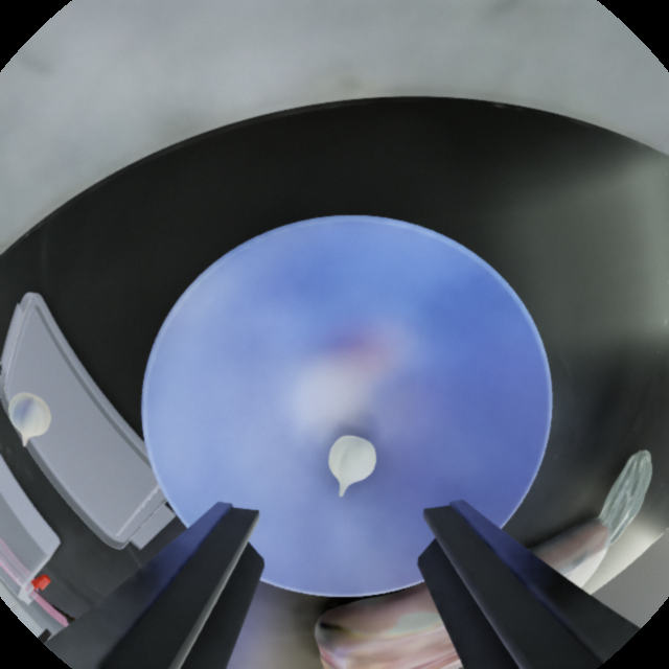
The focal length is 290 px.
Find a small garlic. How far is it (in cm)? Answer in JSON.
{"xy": [349, 452], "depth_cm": 13.2}
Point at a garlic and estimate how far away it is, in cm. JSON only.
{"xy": [32, 420], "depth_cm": 12.6}
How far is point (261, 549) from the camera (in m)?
0.106
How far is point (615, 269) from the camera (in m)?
0.148
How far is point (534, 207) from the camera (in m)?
0.146
